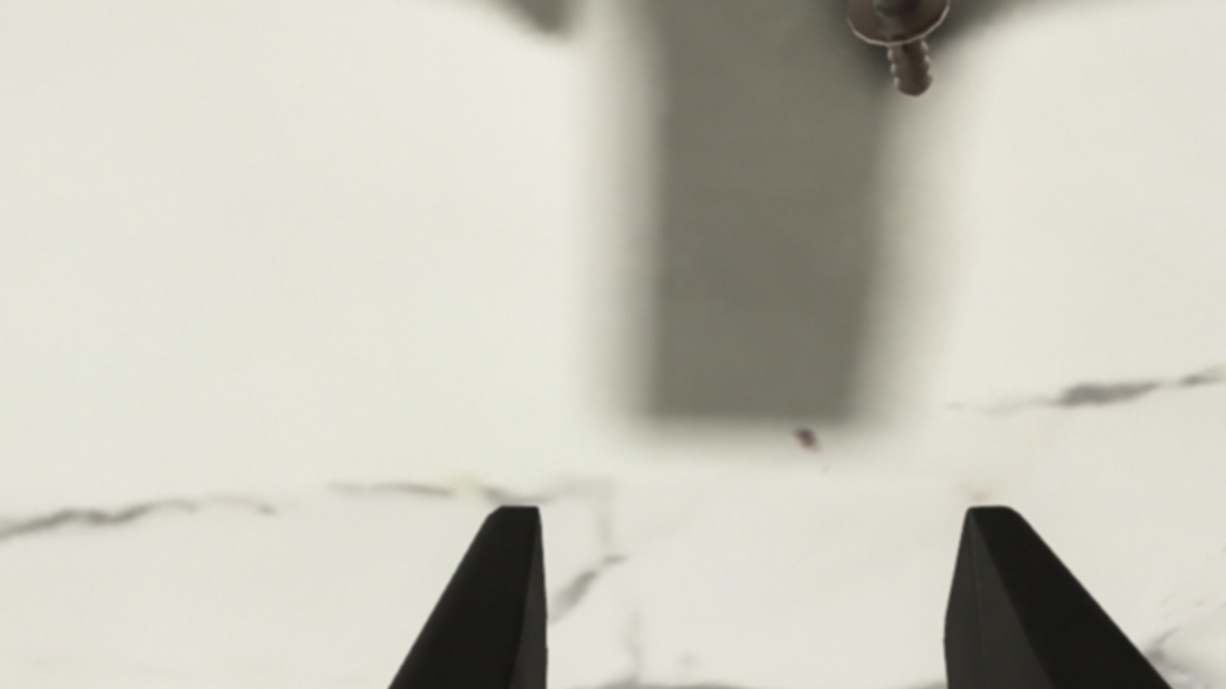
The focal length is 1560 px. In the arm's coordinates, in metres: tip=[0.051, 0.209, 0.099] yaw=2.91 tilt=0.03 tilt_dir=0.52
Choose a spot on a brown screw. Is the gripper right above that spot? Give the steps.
Brown screw: pixel (922, 2)
Spot straight below the gripper: (734, 189)
Error right in the picture ≈ 0.014 m
Error up in the picture ≈ 0.023 m
Picture right, in the arm's axes = (cos(yaw), sin(yaw)) = (cos(2.91), sin(2.91)) = (-0.973, 0.230)
Picture up, in the arm's axes = (-sin(yaw), cos(yaw)) = (-0.230, -0.973)
Move = error right × picture right + error up × picture up = 0.014 × (-0.973, 0.230) + 0.023 × (-0.230, -0.973) = (-0.019, -0.019) m
New position = tip + move = (0.051, 0.209) + (-0.019, -0.019) = (0.032, 0.190) m
Length of the move = √((-0.019)² + (-0.019)²) = 0.027 m
Lined up (within 0.02 m)? 0.027 ≥ 0.02, so no
